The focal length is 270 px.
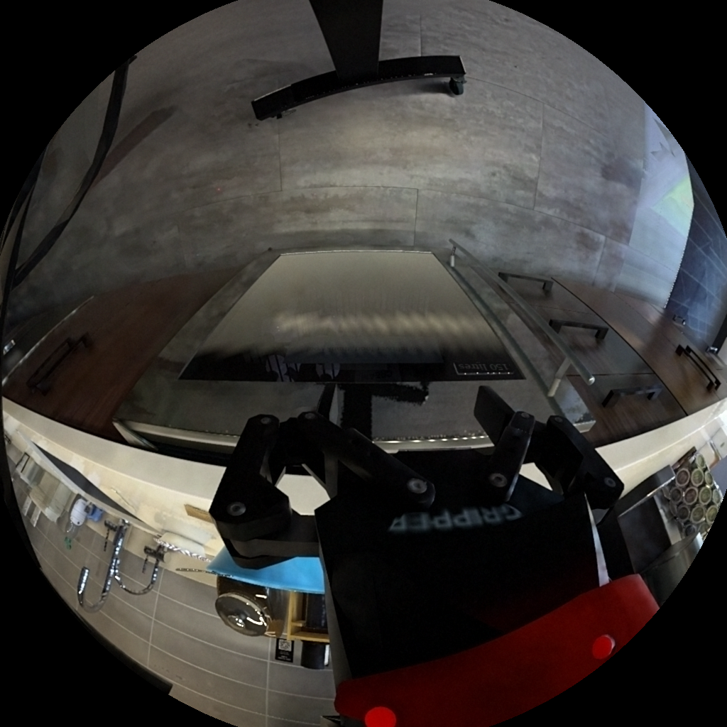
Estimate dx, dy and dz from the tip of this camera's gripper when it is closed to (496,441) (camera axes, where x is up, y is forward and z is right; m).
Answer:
(-0.023, -0.044, 0.043)

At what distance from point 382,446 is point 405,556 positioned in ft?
0.65

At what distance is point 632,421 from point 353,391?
18.69 inches

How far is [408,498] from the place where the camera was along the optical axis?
2.48 inches

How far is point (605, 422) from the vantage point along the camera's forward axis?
0.28 metres

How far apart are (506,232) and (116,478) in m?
1.25

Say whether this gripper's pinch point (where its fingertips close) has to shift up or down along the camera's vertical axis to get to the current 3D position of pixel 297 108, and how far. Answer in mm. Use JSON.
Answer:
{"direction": "up", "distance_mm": 840}

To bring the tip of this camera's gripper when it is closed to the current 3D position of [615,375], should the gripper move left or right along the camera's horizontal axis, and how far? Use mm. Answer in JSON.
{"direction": "right", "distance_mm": 492}

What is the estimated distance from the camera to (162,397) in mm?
262

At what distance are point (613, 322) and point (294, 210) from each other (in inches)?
44.02

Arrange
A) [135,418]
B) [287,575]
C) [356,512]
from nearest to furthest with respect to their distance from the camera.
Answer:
[356,512]
[287,575]
[135,418]

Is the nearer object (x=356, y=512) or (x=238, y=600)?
(x=356, y=512)

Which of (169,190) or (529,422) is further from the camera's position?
(169,190)

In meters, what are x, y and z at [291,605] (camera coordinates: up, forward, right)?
(-0.565, 0.418, -0.168)

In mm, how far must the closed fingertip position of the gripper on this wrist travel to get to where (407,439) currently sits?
78

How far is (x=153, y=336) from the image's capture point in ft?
1.51

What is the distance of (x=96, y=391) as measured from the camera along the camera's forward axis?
318 millimetres

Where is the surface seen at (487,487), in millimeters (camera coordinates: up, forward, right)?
(-36, 65, 36)

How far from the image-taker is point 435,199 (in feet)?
2.50

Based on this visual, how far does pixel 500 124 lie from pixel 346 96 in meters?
0.52

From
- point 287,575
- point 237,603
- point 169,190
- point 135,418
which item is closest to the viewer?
point 287,575

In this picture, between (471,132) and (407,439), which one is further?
(471,132)

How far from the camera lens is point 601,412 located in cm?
30.0

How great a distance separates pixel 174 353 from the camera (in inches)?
13.14

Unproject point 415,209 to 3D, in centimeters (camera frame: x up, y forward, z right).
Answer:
(52.7, 79.2, 17.9)

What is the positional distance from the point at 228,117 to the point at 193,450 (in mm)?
1018

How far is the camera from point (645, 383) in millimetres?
345
